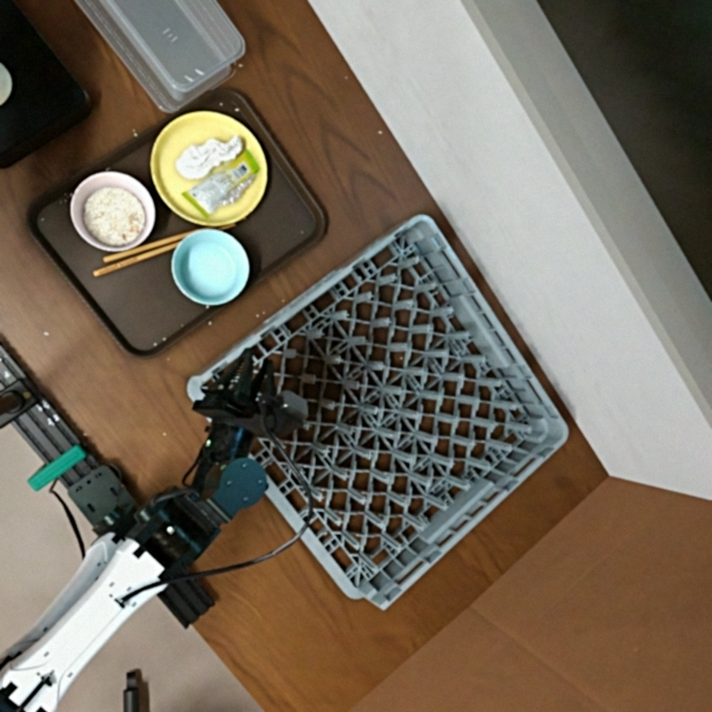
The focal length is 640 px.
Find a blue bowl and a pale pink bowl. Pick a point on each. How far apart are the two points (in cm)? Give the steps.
Blue bowl: pixel (215, 280), depth ≈ 107.1 cm
Pale pink bowl: pixel (112, 178), depth ≈ 99.2 cm
Difference in the image plane ≈ 20.5 cm
Depth difference = 107.1 − 99.2 = 7.9 cm
Total distance = √(difference in the image plane² + depth difference²) = √(20.5² + 7.9²) = 22.0 cm
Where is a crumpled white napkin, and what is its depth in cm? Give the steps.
Pixel: (194, 168)
Edges: (179, 172), (237, 136)
Apparent size = √((237 − 179)² + (172 − 136)²) = 68 px
Actual size ≈ 11.3 cm
Depth = focal length × actual size ÷ apparent size = 640 × 11.3 ÷ 68 = 106.4 cm
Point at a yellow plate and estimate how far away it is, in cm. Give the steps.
Pixel: (165, 147)
Edges: (166, 126), (251, 210)
Apparent size = √((251 − 166)² + (210 − 126)²) = 120 px
Actual size ≈ 18.4 cm
Depth = focal length × actual size ÷ apparent size = 640 × 18.4 ÷ 120 = 98.1 cm
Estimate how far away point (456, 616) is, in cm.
122.1
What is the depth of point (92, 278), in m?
1.016
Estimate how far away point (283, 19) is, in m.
1.110
